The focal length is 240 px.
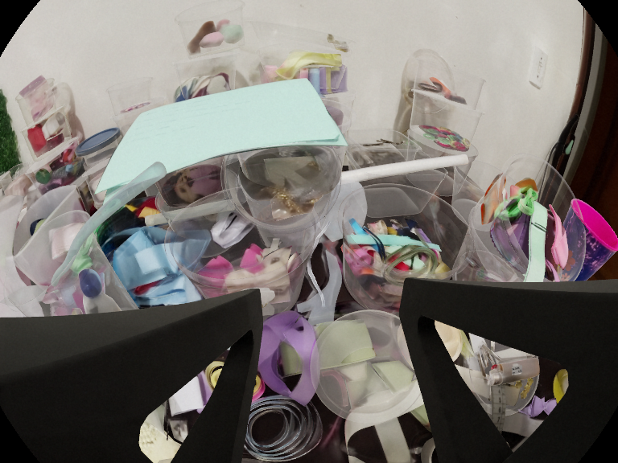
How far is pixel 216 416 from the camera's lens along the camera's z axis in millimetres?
43

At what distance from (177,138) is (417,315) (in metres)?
0.210

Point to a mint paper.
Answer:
[191,133]

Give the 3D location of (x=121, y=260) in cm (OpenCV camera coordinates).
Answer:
(-23.0, 3.6, 23.9)

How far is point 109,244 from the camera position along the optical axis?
261mm

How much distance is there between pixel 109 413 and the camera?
0.48 inches

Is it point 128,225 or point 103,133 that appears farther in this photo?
point 103,133

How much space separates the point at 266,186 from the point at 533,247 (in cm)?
26.6

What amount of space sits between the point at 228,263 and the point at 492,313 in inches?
10.75

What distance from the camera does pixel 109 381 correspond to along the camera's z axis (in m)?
0.014

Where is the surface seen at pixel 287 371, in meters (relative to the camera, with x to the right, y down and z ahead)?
(-0.019, 0.122, 0.188)

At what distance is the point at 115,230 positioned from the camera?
10.80 inches

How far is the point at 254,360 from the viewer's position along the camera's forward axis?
0.061m

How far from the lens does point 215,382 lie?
0.185m

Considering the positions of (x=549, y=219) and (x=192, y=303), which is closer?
(x=192, y=303)

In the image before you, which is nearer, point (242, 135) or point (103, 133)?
point (242, 135)

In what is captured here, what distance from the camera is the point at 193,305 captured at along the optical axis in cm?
3.9

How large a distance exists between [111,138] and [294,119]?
0.394 m
